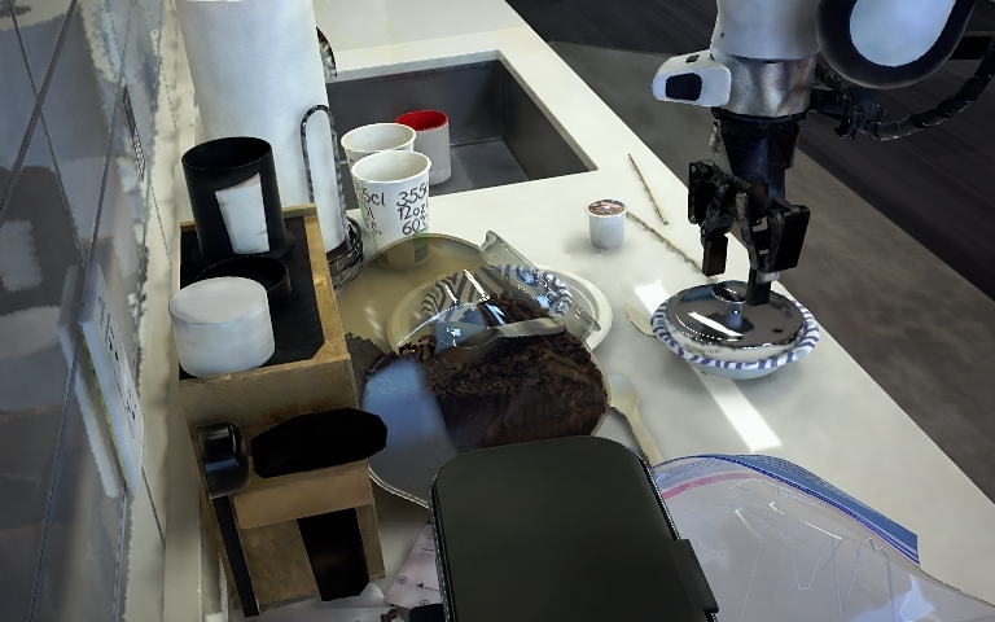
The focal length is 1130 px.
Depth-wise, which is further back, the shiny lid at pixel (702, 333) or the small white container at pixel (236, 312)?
shiny lid

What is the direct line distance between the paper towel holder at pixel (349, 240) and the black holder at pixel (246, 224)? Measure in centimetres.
37.7

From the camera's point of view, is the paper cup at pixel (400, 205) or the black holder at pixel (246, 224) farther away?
paper cup

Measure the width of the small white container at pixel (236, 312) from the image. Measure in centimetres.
6.3

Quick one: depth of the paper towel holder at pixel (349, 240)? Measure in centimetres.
123.9

